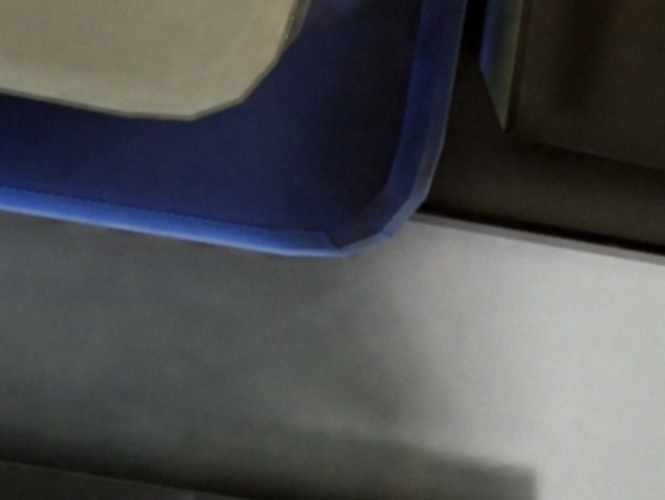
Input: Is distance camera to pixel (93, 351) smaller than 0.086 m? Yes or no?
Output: no
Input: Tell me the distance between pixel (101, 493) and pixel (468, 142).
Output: roughly 0.057 m
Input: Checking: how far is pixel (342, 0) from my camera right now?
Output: roughly 0.156 m
